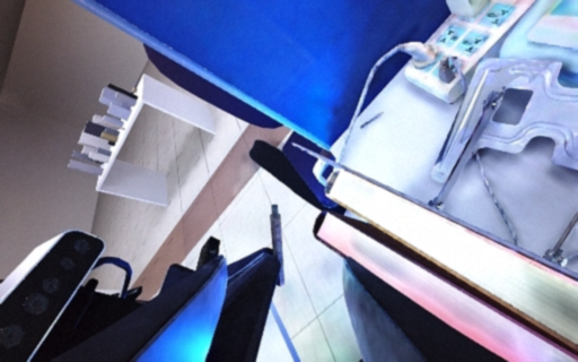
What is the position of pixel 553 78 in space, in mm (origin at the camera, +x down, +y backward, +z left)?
(-106, -278, -274)

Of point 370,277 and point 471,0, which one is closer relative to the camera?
point 370,277

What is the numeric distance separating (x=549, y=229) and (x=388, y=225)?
0.810ft

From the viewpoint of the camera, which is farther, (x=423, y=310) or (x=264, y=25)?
(x=264, y=25)

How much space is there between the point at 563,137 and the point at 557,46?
0.327 ft

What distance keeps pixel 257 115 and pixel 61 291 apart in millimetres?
1001

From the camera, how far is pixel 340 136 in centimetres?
54.3

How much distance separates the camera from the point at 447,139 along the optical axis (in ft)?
1.20

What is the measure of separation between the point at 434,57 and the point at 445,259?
14.44 inches

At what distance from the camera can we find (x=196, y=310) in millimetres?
73

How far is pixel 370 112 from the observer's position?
0.50 m

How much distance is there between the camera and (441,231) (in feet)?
0.48

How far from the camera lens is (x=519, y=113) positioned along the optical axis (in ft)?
1.10

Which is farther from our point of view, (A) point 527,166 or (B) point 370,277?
(A) point 527,166

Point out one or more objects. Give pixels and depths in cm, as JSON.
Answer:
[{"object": "thick book", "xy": [466, 250], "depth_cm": 13.5}]

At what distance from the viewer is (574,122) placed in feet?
0.88

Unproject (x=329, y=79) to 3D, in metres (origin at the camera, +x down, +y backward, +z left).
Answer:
(-0.169, -0.448, -0.067)

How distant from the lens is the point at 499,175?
0.33 metres
